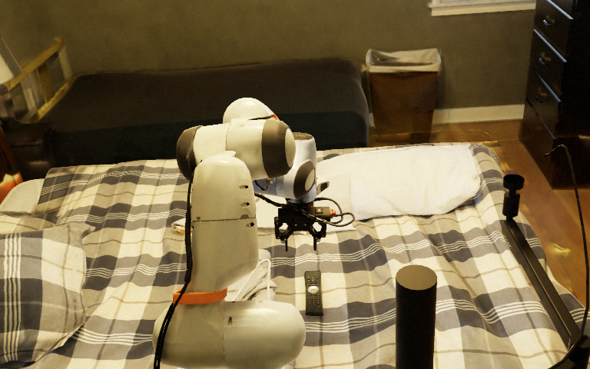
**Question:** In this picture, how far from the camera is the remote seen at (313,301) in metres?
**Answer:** 1.78

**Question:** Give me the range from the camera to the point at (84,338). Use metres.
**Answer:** 1.71

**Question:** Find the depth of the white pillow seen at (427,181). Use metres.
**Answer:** 2.14

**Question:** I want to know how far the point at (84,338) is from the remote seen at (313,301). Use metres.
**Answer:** 0.65

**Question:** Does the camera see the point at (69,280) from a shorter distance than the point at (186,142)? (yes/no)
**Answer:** no

